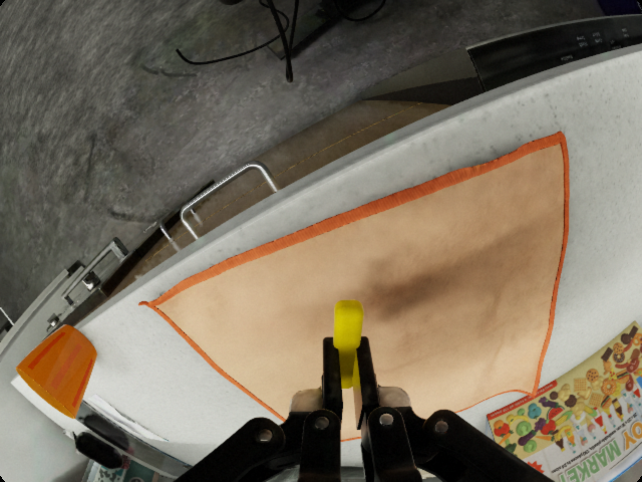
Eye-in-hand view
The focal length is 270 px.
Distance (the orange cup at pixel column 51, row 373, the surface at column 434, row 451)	290 millimeters.
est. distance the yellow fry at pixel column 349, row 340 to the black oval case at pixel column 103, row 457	971 millimeters.
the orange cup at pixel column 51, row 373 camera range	137 millimeters.
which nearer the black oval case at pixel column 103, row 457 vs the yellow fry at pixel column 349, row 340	The yellow fry.
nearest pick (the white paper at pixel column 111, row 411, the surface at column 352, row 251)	The surface at column 352, row 251.
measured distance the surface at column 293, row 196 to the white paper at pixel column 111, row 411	479 millimeters.
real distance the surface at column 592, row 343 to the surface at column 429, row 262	316 millimeters.
